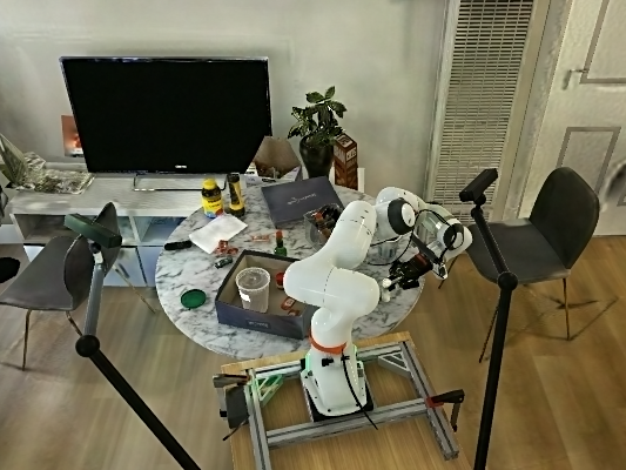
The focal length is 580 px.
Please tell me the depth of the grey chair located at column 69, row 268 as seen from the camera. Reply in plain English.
From the viewpoint of this photo, the grey chair located at column 69, row 268 is 2.34 m away.
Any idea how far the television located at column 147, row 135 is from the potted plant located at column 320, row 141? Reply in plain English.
The distance of the television located at column 147, row 135 from the potted plant located at column 320, row 141 is about 0.86 m.
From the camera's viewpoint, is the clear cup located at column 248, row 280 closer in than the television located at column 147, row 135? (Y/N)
Y
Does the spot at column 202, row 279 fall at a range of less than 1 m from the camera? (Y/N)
N
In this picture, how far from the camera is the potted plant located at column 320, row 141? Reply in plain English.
The depth of the potted plant located at column 320, row 141 is 2.67 m.
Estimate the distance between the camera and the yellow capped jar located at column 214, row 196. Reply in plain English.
From the viewpoint of this photo, the yellow capped jar located at column 214, row 196 is 2.42 m away.
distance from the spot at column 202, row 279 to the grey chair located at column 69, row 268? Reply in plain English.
In the real scene, the spot at column 202, row 279 and the grey chair located at column 69, row 268 are separated by 0.57 m, point to point.
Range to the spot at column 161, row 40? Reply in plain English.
The spot at column 161, row 40 sits 2.79 m from the camera.
